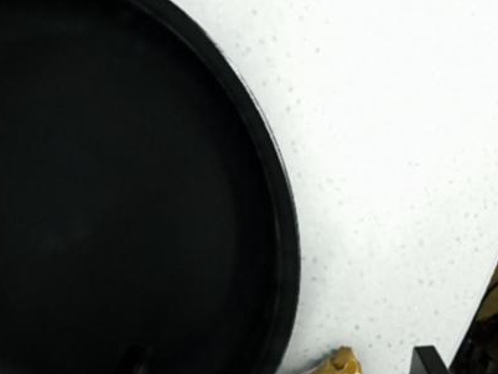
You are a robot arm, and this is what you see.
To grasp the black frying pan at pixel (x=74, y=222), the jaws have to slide left.
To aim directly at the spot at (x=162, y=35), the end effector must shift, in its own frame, up.
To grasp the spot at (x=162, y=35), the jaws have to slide left.
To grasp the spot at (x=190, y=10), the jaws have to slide left.
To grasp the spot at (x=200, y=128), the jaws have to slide left.
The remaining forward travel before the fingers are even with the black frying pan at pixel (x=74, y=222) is 8.8cm.
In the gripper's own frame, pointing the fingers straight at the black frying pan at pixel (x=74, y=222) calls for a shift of 11.7cm to the left and 2.2cm up.
